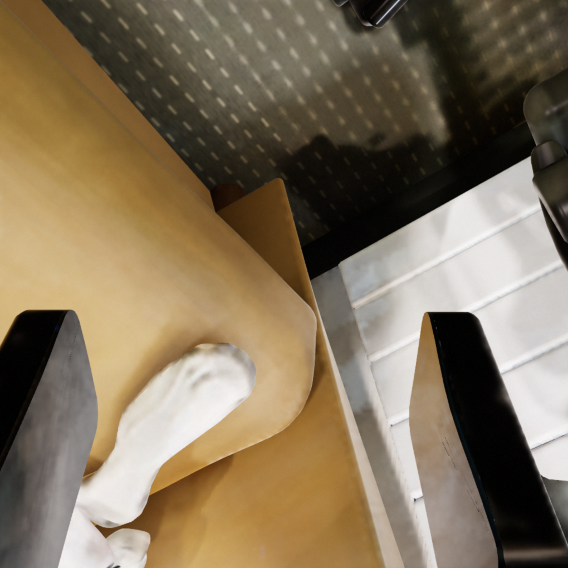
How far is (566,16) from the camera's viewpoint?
75.4 centimetres

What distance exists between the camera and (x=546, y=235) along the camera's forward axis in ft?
2.113

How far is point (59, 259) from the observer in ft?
1.172

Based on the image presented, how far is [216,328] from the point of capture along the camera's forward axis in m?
0.442

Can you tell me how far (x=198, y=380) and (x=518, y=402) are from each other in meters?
0.301

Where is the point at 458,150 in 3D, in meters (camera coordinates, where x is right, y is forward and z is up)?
(0.227, 0.863, 0.175)

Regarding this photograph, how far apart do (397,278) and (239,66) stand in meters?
0.294

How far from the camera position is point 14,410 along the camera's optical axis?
7.0 centimetres

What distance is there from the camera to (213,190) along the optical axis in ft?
2.764

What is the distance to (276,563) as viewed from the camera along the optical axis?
461 millimetres

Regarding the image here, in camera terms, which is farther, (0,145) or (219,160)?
(219,160)

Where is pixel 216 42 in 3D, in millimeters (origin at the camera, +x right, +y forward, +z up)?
(-73, 714, 261)

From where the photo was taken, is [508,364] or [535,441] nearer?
[535,441]

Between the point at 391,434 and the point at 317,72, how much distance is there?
413 mm

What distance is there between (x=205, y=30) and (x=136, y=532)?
0.504 meters

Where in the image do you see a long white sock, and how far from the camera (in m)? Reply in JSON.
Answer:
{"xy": [142, 448], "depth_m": 0.423}

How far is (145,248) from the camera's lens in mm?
392

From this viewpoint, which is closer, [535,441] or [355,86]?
[535,441]
